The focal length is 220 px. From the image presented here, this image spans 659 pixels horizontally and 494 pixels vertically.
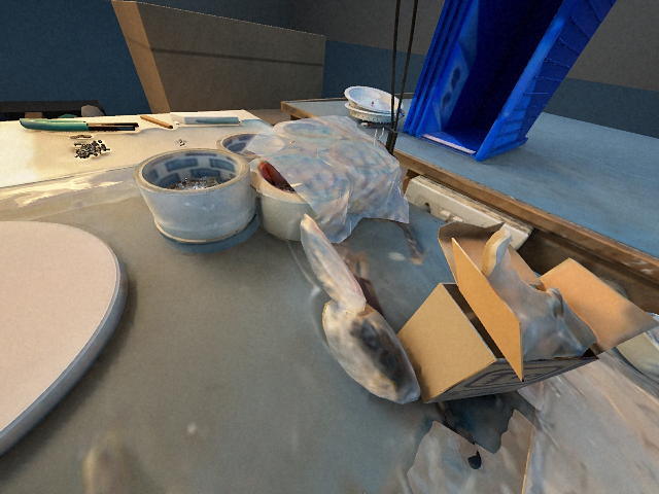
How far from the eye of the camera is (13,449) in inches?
4.05

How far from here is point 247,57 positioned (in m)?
1.138

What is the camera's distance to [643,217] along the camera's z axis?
39.7cm

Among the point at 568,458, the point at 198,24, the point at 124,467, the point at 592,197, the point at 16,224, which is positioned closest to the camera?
the point at 124,467

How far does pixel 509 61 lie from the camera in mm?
668

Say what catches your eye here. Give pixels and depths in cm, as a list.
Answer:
- light housing [359, 94]: 69.7 cm
- white tape roll [214, 216]: 18.8 cm
- small cardboard box [492, 300]: 9.3 cm
- clear plastic bag [336, 161]: 22.9 cm

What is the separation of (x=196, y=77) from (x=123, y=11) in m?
0.405

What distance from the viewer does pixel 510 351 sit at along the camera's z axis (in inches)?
3.48

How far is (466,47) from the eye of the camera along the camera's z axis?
52.3cm

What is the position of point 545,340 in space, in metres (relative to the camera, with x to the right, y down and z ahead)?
(0.100, 0.043, 0.103)

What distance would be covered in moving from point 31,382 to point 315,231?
6.82 inches

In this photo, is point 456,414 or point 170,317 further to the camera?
point 170,317

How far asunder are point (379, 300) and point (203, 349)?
13.4 centimetres

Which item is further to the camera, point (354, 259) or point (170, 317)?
point (354, 259)

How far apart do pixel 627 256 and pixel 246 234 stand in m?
0.514

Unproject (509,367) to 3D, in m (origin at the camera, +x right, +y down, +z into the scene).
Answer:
(0.084, 0.057, 0.104)

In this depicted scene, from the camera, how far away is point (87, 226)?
0.211 meters

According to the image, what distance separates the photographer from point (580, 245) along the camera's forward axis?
0.346m
